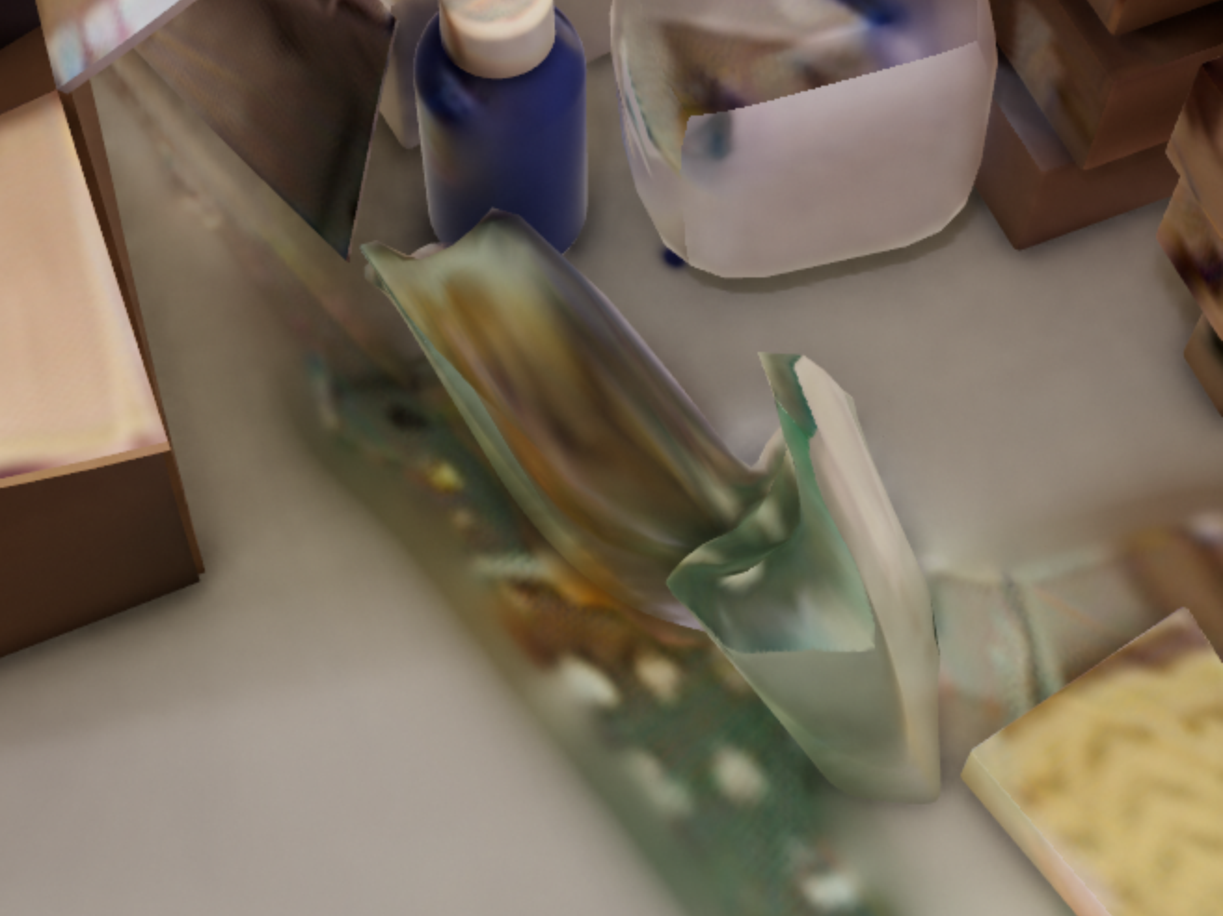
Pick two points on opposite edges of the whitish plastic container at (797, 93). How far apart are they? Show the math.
Actual size ≈ 12.8 cm
Edge pixels: (616, 93), (991, 93)
Size in pixels = 991 − 616 = 375 px
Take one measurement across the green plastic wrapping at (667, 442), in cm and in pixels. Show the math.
Actual size ≈ 22.9 cm
Edge pixels: (431, 243), (939, 671)
Size in pixels = √((939 − 431)² + (671 − 243)²) = 664 px
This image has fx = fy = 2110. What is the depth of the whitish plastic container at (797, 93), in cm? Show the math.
Distance from the camera = focal length × actual size ÷ size in pixels = 2110 × 12.8 ÷ 375 = 72.0 cm
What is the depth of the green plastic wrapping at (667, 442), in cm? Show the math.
Distance from the camera = focal length × actual size ÷ size in pixels = 2110 × 22.9 ÷ 664 = 72.8 cm
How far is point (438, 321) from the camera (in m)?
0.734
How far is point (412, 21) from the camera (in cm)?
77.1
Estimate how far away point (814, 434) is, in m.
0.703
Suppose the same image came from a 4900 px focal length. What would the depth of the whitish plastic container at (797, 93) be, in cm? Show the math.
Distance from the camera = focal length × actual size ÷ size in pixels = 4900 × 12.8 ÷ 375 = 167.3 cm
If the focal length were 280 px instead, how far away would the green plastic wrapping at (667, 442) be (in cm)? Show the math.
Distance from the camera = focal length × actual size ÷ size in pixels = 280 × 22.9 ÷ 664 = 9.7 cm
